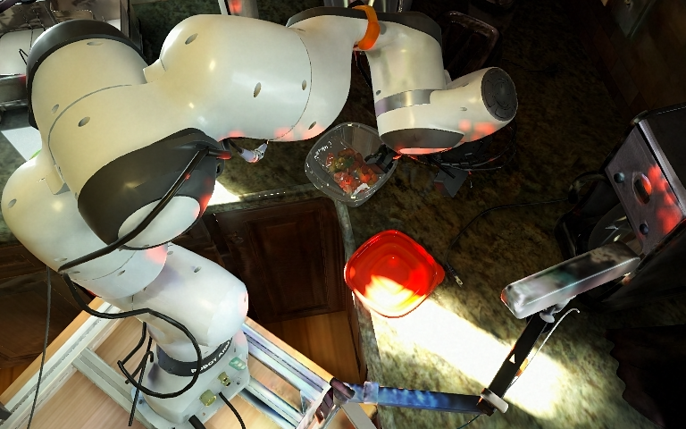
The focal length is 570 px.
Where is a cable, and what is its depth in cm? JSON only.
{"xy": [456, 275], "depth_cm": 104.9}
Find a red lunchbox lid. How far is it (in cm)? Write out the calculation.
Position in the image: (400, 285)
Opposite edges: (362, 244), (421, 304)
Size in the image = √((421 - 362)² + (304 - 244)²) = 84 px
Physical size ≈ 16.0 cm
Distance = focal length · physical size / size in the image = 570 · 16.0 / 84 = 108.6 cm
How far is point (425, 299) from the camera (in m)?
1.048
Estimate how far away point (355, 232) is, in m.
1.120
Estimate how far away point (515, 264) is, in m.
1.082
